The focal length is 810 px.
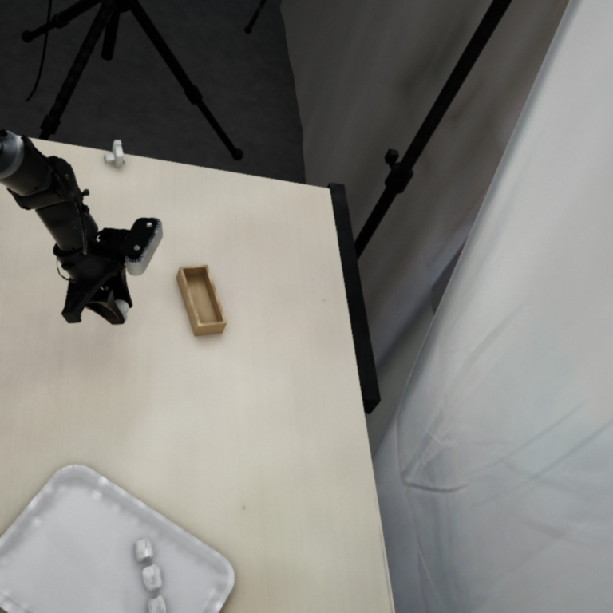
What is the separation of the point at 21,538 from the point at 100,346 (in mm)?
306

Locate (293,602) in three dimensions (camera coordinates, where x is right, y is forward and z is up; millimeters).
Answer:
(-17, 1072, -391)

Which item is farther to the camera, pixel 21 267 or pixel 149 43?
pixel 149 43

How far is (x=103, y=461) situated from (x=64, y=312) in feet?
0.693

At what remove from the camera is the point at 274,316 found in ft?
4.406

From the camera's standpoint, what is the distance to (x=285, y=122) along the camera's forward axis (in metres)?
2.817

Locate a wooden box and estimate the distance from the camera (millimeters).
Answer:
(209,316), 1291 millimeters

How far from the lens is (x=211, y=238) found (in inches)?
55.04

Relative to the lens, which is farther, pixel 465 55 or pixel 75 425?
pixel 465 55

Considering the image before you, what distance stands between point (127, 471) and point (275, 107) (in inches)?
77.95

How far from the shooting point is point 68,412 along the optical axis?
1.125 metres

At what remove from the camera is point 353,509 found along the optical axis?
1.181 meters

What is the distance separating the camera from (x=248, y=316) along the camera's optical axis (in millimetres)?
1325

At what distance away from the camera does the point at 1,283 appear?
3.971ft

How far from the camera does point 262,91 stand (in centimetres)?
287.8

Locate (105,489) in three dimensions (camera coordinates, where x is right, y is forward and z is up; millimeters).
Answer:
(-264, 1065, -241)

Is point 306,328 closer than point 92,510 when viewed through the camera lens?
No

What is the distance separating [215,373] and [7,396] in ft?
0.984
